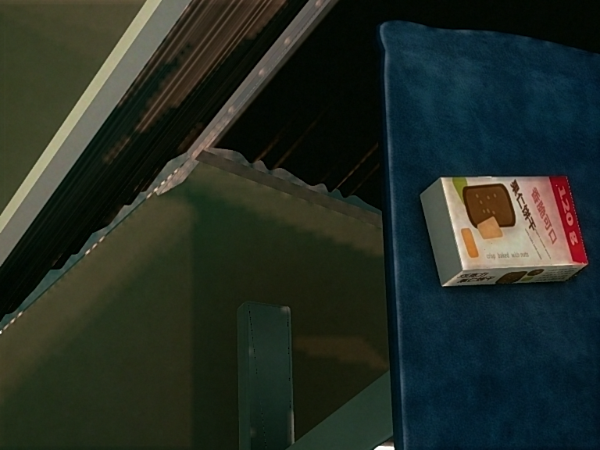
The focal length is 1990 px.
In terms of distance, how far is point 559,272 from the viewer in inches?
81.09

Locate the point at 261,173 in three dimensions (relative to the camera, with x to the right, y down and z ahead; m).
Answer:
(-0.053, -0.070, 2.710)

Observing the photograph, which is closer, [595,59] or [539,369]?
[539,369]

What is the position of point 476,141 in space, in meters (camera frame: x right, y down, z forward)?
(0.188, -0.089, 2.118)

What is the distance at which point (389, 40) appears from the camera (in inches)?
83.68

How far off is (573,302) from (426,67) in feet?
0.97

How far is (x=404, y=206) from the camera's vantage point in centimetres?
204.7

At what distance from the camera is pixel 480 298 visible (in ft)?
6.69

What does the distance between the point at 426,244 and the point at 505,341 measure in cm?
12.7

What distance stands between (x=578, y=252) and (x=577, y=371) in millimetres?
123

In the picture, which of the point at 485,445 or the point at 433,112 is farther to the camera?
the point at 433,112

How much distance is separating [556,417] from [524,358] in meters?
0.07

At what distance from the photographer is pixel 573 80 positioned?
86.91 inches

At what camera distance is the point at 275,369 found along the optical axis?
2.71m

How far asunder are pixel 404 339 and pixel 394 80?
29.5 cm

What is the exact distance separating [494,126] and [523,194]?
0.11 metres

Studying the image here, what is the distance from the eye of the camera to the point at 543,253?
2035 millimetres

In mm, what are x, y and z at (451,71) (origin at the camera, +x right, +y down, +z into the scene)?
(164, -166, 2143)

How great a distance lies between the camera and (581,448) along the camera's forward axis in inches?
79.36

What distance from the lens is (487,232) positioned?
2.02 meters
